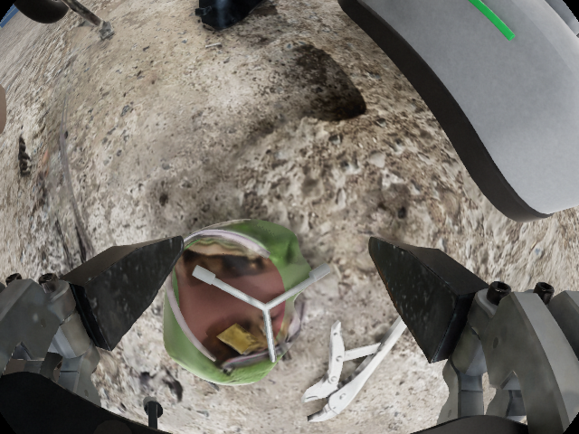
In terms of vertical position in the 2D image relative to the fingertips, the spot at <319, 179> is further up.
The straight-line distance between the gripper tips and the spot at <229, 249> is 4.8 inches.
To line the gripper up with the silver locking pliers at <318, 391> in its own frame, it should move 1.6 inches right and 8.7 inches down.
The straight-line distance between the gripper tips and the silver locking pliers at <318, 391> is 9.3 inches.
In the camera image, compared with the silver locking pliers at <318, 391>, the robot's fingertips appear higher.
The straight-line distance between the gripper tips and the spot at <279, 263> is 5.5 inches.
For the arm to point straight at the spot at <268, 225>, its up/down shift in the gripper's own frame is 1.5 inches down.
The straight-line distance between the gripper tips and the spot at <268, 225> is 6.4 inches.
